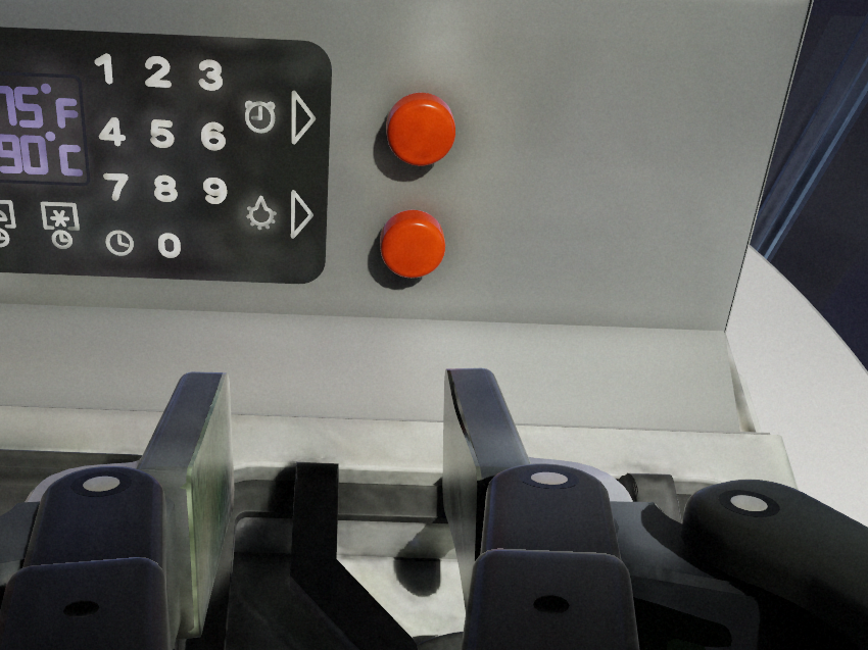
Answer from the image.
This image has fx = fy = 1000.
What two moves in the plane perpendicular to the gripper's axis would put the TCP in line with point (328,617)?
0.1cm left and 5.1cm down.
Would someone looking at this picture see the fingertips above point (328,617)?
Yes.
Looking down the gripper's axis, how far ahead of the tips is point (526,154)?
Around 8.4cm.
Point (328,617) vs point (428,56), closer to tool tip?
Point (328,617).
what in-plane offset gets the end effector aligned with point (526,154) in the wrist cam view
4.2cm right and 3.2cm up.
